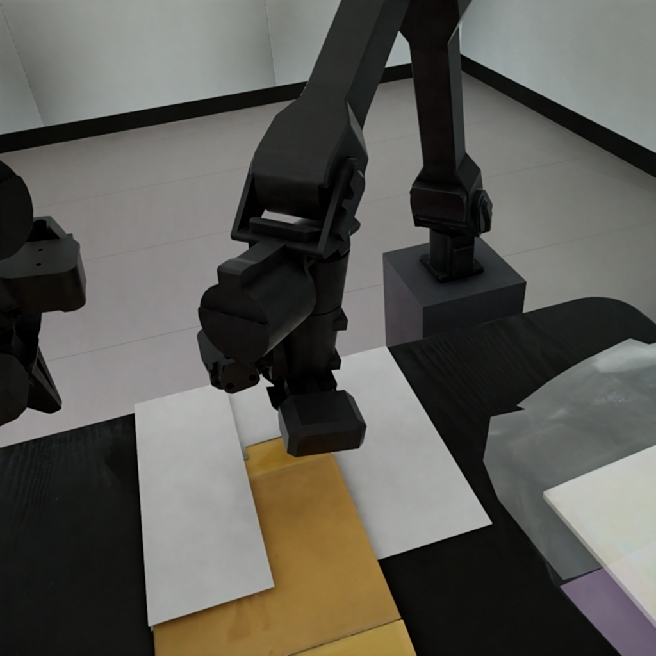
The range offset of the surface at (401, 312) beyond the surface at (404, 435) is 25.6 centimeters.
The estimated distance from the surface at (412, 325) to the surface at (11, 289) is 52.1 centimeters.
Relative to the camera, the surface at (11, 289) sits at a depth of 40.7 centimeters.
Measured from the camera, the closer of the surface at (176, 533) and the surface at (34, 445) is the surface at (176, 533).
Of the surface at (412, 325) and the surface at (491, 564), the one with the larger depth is the surface at (412, 325).
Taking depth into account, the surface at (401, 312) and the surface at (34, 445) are 47.3 centimeters apart.
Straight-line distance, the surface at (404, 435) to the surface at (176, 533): 22.3 centimeters.
